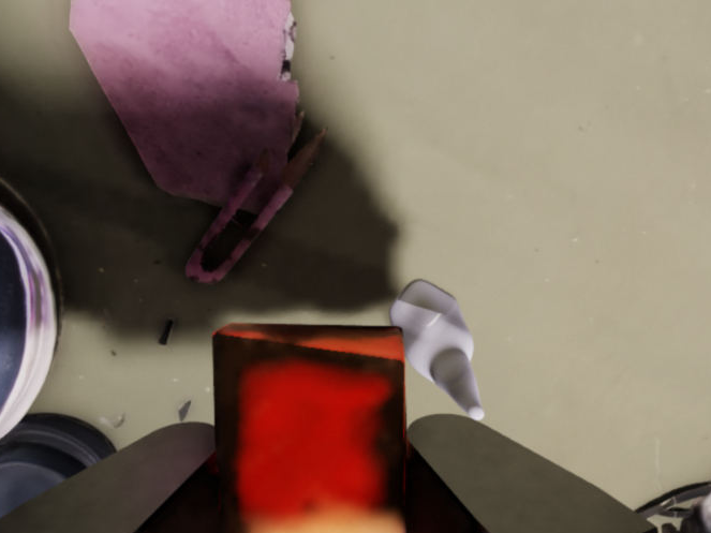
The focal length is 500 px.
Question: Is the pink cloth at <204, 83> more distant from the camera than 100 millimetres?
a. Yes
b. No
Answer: a. Yes

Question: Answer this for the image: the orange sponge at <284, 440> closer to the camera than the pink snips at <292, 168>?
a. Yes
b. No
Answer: a. Yes

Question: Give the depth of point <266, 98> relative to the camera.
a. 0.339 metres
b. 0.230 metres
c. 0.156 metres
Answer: b. 0.230 metres

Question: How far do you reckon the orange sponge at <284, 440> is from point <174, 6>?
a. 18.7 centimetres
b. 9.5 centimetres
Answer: a. 18.7 centimetres

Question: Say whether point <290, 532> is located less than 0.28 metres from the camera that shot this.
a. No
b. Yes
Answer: b. Yes

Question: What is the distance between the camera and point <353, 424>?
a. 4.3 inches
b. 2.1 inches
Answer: a. 4.3 inches

